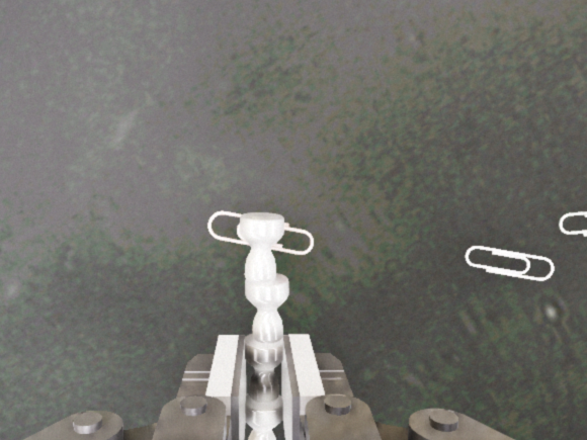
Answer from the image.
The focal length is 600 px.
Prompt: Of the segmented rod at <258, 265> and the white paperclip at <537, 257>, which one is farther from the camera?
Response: The white paperclip

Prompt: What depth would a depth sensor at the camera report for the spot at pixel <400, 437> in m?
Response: 0.113 m

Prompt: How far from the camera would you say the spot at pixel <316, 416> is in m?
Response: 0.110 m

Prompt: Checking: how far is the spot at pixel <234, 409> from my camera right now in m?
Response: 0.120 m

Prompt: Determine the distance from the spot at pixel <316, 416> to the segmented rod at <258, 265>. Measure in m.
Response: 0.045 m

